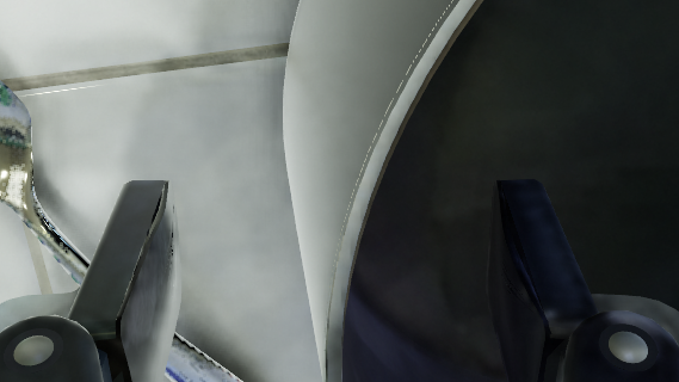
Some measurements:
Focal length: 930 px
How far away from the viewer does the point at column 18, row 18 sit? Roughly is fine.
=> 19 cm
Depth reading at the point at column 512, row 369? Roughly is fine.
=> 12 cm
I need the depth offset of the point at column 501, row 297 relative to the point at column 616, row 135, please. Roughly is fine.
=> -9 cm
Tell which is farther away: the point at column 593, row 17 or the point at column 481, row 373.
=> the point at column 481, row 373
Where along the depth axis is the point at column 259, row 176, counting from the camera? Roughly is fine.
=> 21 cm
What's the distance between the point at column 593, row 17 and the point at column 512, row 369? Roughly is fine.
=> 11 cm
